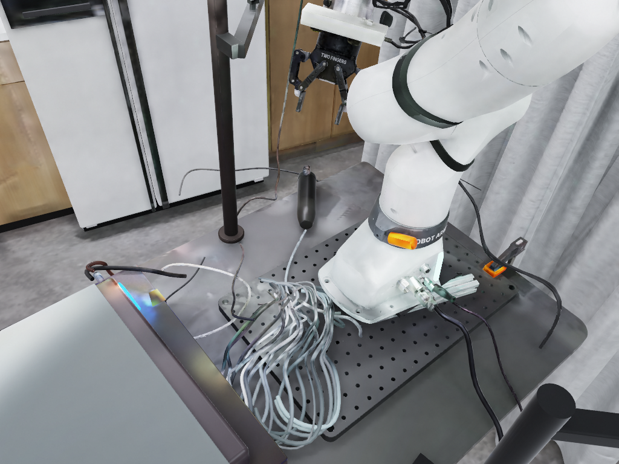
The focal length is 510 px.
### camera distance: point (470, 17) less than point (425, 418)? Answer yes or no.
yes

### Does the gap between the lens and the black cylinder near (303, 218) exceed 200 centimetres? Answer yes or no.
no

### If I'm looking through this camera, how far away is point (244, 260), in centimetres?
about 96.9 centimetres

### Does the camera see point (69, 345) from a shorter distance than point (82, 127)? Answer yes or no.
yes

